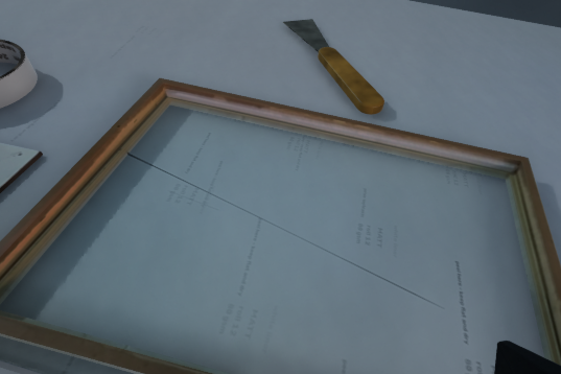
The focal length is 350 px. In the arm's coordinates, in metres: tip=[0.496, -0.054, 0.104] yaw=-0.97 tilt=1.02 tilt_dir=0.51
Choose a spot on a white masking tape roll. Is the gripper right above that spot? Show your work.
White masking tape roll: pixel (2, 86)
Spot straight below the gripper: below the image
Offset right in the image ≈ -0.229 m
Offset up in the image ≈ 0.236 m
Image right, in the arm's axes = (cos(yaw), sin(yaw)) = (cos(-0.97), sin(-0.97)) = (0.565, -0.825)
Image up, in the arm's axes = (-sin(yaw), cos(yaw)) = (0.825, 0.565)
Move = offset right × image right + offset up × image up = -0.229 × (0.565, -0.825) + 0.236 × (0.825, 0.565) = (0.065, 0.322) m
Goal = tip + move = (0.496, -0.054) + (0.065, 0.322) = (0.561, 0.268) m
Length of the move = √(0.065² + 0.322²) = 0.328 m
Lined up (within 0.02 m)? 0.328 ≥ 0.02, so no
